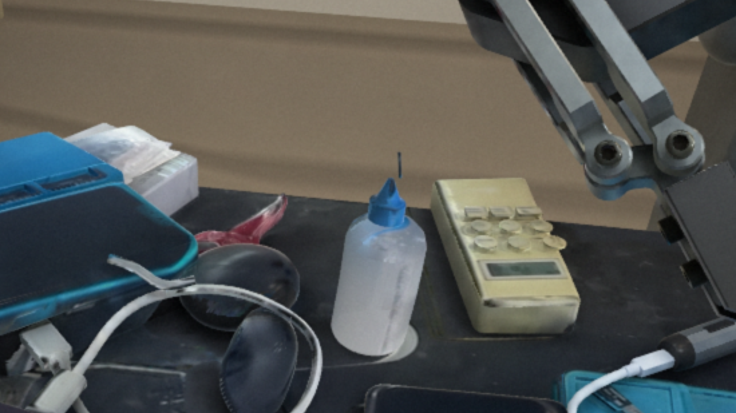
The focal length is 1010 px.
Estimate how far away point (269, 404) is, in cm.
42.7
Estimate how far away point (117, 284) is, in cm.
46.0
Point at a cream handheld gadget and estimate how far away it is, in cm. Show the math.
Position in the image: (495, 285)
Edge pixels: (453, 273), (559, 236)
Size in pixels = √((559 - 453)² + (273 - 236)²) = 112 px
Physical size ≈ 5.6 cm
Depth = focal length · physical size / size in pixels = 1010 · 5.6 / 112 = 50.5 cm
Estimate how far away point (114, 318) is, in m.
0.436
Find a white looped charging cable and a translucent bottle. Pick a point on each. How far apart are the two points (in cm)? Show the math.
White looped charging cable: at (64, 382), depth ≈ 41.0 cm
Translucent bottle: at (380, 314), depth ≈ 44.9 cm
Difference in the image plane ≈ 13.4 cm
Depth difference = 44.9 - 41.0 = 3.9 cm
Total distance = √(difference in the image plane² + depth difference²) = √(13.4² + 3.9²) = 14.0 cm
